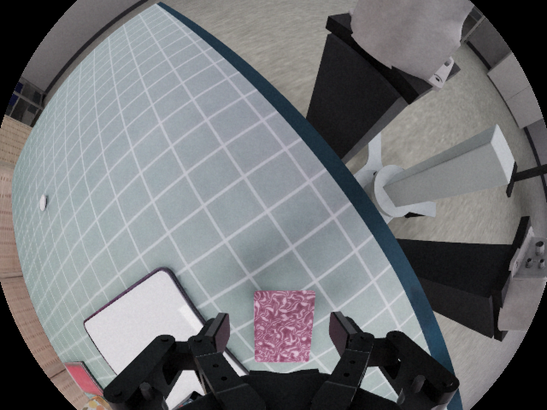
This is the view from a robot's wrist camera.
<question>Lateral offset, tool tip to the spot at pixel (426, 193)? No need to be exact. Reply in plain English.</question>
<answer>I need to move sideways to line up with the spot at pixel (426, 193), and the move is 14 inches to the right.</answer>
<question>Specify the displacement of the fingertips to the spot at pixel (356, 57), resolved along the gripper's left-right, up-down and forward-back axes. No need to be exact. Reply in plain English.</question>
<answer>The TCP reaches the spot at pixel (356, 57) after a tool-frame translation of 4 inches to the right, 12 inches up and 2 inches forward.</answer>
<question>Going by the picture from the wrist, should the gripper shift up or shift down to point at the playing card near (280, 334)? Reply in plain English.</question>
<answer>Aiming the end effector at the playing card near (280, 334) requires, in the camera image, a move down.</answer>
